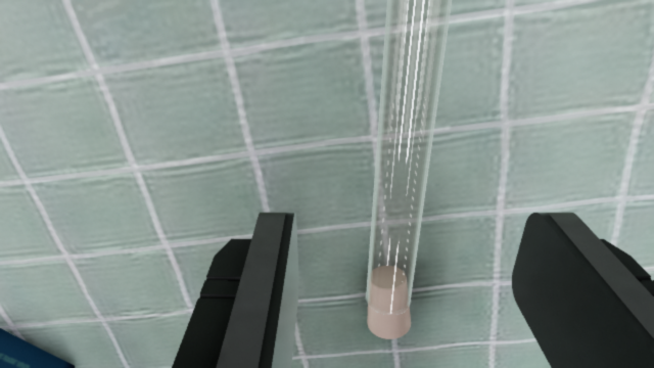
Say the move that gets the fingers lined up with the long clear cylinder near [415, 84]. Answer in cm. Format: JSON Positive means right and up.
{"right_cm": 1.0, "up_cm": 1.7}
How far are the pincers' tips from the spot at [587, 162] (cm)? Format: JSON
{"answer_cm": 11.7}
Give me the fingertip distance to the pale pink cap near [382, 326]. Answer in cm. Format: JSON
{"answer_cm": 10.9}
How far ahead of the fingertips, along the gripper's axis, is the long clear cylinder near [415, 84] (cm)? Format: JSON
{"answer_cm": 6.4}
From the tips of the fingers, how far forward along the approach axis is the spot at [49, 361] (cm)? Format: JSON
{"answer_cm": 8.2}
